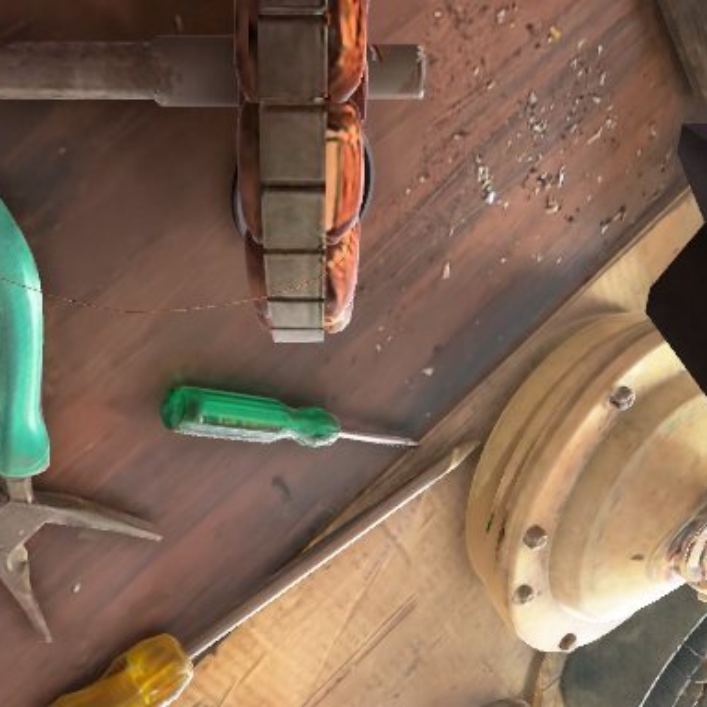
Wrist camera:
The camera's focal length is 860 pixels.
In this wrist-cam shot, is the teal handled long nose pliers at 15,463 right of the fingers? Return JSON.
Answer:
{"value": false}
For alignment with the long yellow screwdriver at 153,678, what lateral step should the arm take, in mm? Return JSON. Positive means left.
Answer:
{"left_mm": 59}
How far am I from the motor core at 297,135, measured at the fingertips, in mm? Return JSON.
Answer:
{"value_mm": 48}
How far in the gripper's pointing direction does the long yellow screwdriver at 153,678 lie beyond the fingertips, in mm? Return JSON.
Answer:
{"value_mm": 118}
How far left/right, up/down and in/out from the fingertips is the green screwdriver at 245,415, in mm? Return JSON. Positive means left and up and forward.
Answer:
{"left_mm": 23, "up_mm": -135, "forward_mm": 151}
